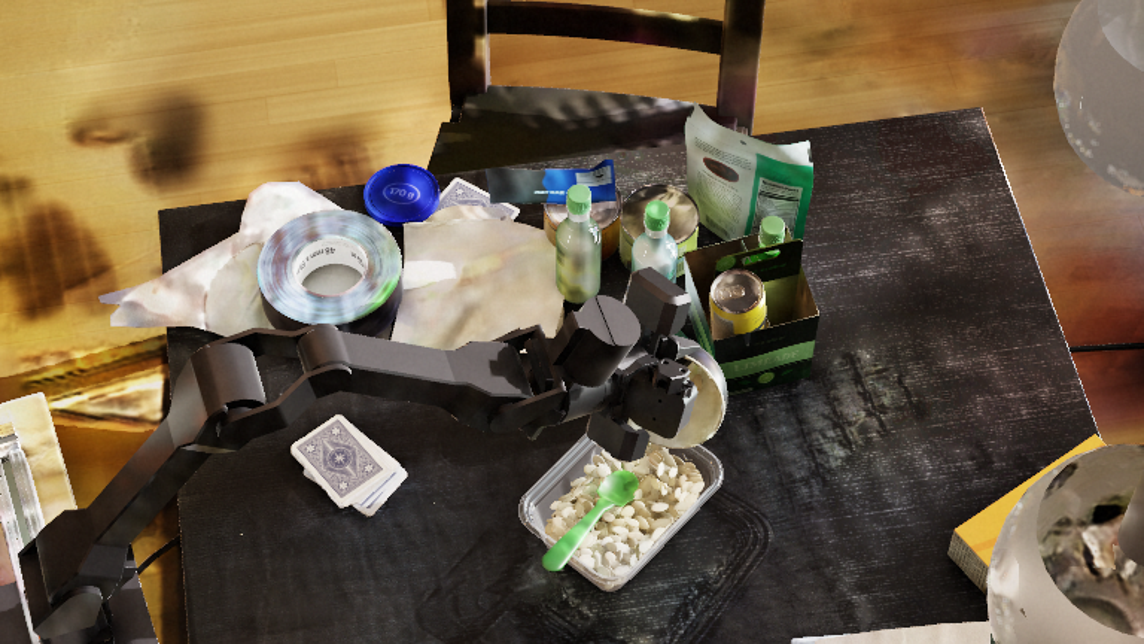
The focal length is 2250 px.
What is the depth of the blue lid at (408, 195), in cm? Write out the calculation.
True span ≈ 8.6 cm
Edge pixels: (363, 195), (440, 195)
Span in pixels = 440 − 363 = 77 px
Distance = focal length × true span / span in pixels = 2250 × 8.6 / 77 = 251.3 cm
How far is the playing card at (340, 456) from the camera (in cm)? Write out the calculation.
True span ≈ 6.3 cm
Edge pixels: (317, 478), (361, 438)
Span in pixels = √((361 − 317)² + (478 − 438)²) = 59 px
Distance = focal length × true span / span in pixels = 2250 × 6.3 / 59 = 240.3 cm
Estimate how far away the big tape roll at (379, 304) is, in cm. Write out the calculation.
True span ≈ 15.6 cm
Edge pixels: (257, 266), (403, 276)
Span in pixels = √((403 − 257)² + (276 − 266)²) = 146 px
Distance = focal length × true span / span in pixels = 2250 × 15.6 / 146 = 240.4 cm
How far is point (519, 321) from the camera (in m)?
2.413
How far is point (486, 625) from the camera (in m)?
2.210
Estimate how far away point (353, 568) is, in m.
2.246
